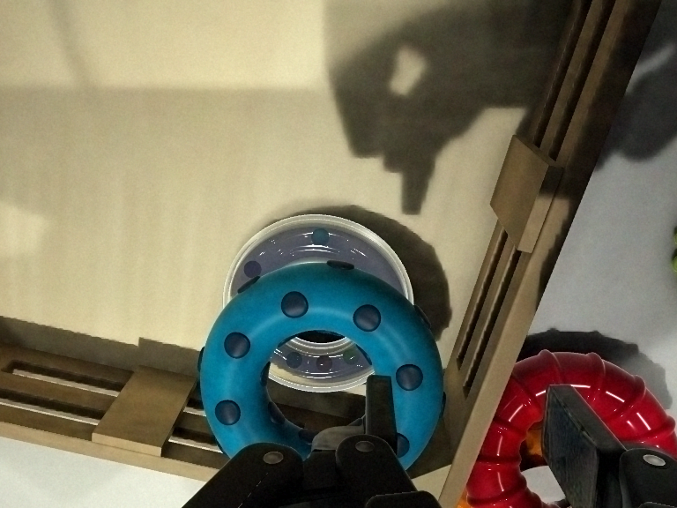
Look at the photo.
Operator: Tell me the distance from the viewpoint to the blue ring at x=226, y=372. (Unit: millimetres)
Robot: Around 213 millimeters.
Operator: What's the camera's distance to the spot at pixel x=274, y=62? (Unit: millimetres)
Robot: 220 millimeters or so.
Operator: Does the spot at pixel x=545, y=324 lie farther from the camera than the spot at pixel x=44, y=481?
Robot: No
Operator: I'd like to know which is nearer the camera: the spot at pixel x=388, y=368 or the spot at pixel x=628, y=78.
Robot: Going with the spot at pixel x=628, y=78.
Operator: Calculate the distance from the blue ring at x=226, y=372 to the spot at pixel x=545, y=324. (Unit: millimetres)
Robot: My estimate is 146 millimeters.
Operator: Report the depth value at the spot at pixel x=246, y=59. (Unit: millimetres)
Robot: Estimated at 220 millimeters.
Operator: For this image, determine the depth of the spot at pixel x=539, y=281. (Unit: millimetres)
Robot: Looks like 193 millimeters.
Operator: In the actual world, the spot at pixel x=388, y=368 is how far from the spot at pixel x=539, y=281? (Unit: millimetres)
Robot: roughly 63 millimeters
